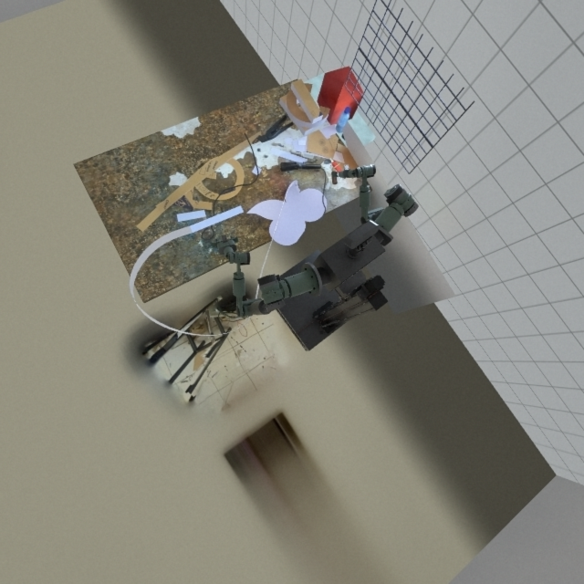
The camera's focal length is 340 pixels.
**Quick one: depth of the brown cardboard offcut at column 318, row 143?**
around 7.8 ft

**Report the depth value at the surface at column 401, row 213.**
around 5.5 ft

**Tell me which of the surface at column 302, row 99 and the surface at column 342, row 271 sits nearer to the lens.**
the surface at column 342, row 271

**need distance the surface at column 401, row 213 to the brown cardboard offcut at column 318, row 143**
around 3.4 ft

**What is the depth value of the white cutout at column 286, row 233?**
around 7.3 ft

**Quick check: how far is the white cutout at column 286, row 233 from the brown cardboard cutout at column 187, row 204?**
around 2.2 ft

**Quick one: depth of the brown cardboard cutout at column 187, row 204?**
around 7.1 ft

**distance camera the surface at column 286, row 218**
around 7.4 ft

